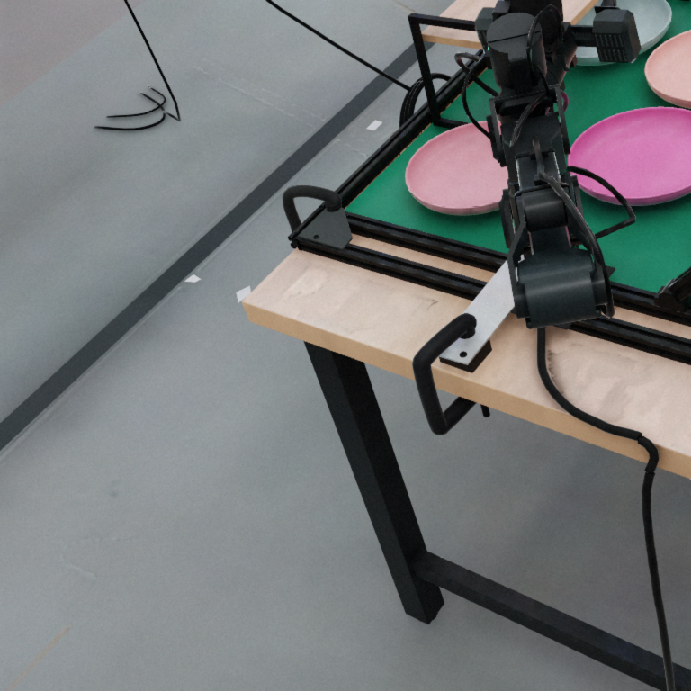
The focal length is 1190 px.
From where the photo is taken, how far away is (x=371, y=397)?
1.68 meters

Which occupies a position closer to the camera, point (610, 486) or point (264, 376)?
point (610, 486)

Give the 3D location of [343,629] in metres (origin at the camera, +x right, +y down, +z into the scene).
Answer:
(-0.004, 0.491, 2.051)

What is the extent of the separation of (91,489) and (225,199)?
0.98 m

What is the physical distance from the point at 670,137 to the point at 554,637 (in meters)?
0.75

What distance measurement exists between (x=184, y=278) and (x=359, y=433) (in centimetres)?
133.5

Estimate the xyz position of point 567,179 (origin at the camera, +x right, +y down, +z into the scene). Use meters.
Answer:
(0.239, -0.179, 1.276)

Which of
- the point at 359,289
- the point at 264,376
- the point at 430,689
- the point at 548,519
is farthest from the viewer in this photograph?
the point at 264,376

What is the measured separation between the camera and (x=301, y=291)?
153.7cm

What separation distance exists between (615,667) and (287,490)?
2.667 feet

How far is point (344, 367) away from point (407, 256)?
0.18 metres

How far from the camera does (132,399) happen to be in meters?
2.63

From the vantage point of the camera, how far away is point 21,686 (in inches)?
84.08

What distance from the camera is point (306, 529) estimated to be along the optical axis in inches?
88.00

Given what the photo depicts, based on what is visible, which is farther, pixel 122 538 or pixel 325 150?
pixel 325 150

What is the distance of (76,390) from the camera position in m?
2.71

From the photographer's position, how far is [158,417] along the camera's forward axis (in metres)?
2.57

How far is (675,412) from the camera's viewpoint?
1.23 meters

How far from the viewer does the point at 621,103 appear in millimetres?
1658

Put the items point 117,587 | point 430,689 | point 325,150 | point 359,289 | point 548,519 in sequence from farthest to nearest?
point 325,150
point 117,587
point 548,519
point 430,689
point 359,289

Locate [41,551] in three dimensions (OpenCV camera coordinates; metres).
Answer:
(-0.606, 0.411, 2.367)

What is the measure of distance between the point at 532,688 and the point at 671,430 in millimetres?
807

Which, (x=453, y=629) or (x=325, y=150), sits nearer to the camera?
(x=453, y=629)
